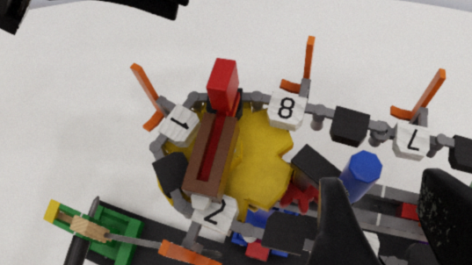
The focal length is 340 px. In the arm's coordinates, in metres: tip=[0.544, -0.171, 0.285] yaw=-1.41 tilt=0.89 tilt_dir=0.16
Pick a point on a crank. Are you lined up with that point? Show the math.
Crank: pixel (360, 176)
Spot straight below the gripper: (317, 252)
Gap right in the picture ≈ -0.005 m, ignoring height (the point only appears right of the landing spot because of the viewpoint)
Gap up in the picture ≈ 0.009 m
Picture right, in the arm's axes = (cos(yaw), sin(yaw)) = (cos(-1.41), sin(-1.41)) = (0.160, -0.987)
Picture up, in the arm's axes = (-sin(yaw), cos(yaw)) = (0.987, 0.160)
Move = gap right · picture right + gap up · picture up = -0.005 · (0.160, -0.987) + 0.009 · (0.987, 0.160) = (0.008, 0.006) m
Goal = tip + move = (0.544, -0.171) + (0.008, 0.006) = (0.552, -0.165) m
Distance to move = √(0.008² + 0.006²) = 0.010 m
Lined up (within 0.02 m)? 0.010 < 0.02, so yes
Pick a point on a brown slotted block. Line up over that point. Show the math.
Brown slotted block: pixel (199, 188)
Spot straight below the gripper: (317, 252)
Gap right in the picture ≈ -0.077 m
Gap up in the picture ≈ 0.020 m
Picture right, in the arm's axes = (cos(yaw), sin(yaw)) = (cos(-1.41), sin(-1.41)) = (0.160, -0.987)
Picture up, in the arm's axes = (-sin(yaw), cos(yaw)) = (0.987, 0.160)
Move = gap right · picture right + gap up · picture up = -0.077 · (0.160, -0.987) + 0.020 · (0.987, 0.160) = (0.007, 0.079) m
Goal = tip + move = (0.544, -0.171) + (0.007, 0.079) = (0.551, -0.092) m
Distance to move = √(0.007² + 0.079²) = 0.079 m
Lined up before moving (within 0.02 m)? 0.079 ≥ 0.02, so no
